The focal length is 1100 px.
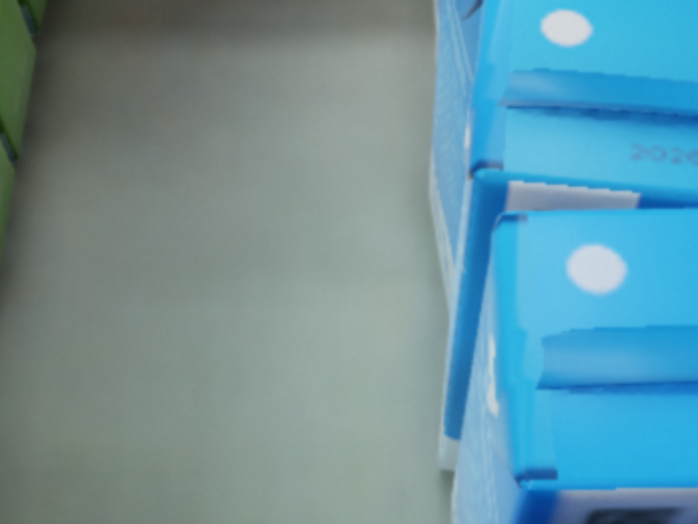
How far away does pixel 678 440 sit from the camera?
0.411 feet

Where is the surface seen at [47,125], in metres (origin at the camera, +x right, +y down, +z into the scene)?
(-0.079, -0.036, 0.292)

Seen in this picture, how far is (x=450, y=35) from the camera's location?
20.9cm

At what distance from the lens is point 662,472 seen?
12.3 centimetres

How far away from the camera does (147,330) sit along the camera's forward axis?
10.16 inches

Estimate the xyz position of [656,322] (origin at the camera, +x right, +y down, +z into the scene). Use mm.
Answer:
(38, 7, 134)

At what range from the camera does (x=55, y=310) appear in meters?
0.261

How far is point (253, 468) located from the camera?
0.784 feet

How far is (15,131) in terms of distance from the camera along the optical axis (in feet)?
0.923

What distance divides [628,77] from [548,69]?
1.2 centimetres

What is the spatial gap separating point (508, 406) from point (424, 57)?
18.7 centimetres

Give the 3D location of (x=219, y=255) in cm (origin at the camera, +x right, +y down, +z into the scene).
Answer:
(-3.1, -0.1, 26.9)

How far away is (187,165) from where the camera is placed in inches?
11.16

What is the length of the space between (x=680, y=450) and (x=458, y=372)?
7.4 cm

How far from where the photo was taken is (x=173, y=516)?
0.234 meters
